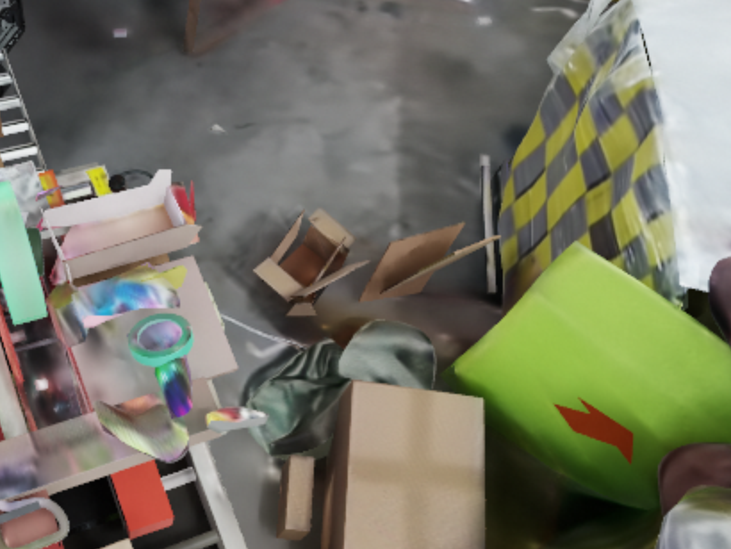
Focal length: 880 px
What's the camera depth reading for pixel (4,204)? Measure in m. Number only. -> 1.19
At what distance from the camera does pixel (98,177) appear? Measure in m. Number only. -> 1.92
Pixel (82,223) is how far from the camera? Measure in m. Number only. -> 1.56
Depth estimate for the open brown box located at (323,254), please. Measure in m. Number only. -> 2.60
Are the camera and pixel (134,530) separated by more than 0.9 meters? Answer yes or no. -> yes
I'd like the distance from the camera to pixel (34,286). Measure in m. Number only. -> 1.19
Pick the nearer of pixel (213,514) and pixel (27,517). -> pixel (27,517)
